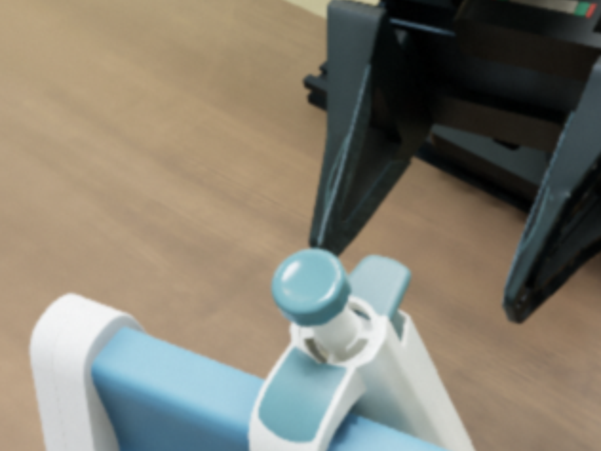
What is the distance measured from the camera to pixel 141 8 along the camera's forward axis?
1057 mm

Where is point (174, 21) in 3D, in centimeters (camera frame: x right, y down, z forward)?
(-7.9, -12.6, 103.9)

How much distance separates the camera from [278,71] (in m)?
0.981

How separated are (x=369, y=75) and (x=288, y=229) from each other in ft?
1.148

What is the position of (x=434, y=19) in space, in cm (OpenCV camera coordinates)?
(4.5, -7.0, 57.5)

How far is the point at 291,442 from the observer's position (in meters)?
0.416

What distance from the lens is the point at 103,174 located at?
947 mm

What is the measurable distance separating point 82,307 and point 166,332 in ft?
1.246

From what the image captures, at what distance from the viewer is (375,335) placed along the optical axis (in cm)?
41.9

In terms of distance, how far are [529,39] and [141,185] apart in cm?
44.5

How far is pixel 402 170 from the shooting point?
57.5 cm

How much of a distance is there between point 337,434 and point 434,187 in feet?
1.540

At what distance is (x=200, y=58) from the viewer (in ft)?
3.302

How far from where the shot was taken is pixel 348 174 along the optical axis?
21.18 inches

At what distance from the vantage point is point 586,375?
2.528 feet

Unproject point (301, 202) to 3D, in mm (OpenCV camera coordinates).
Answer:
(0, -12, 895)
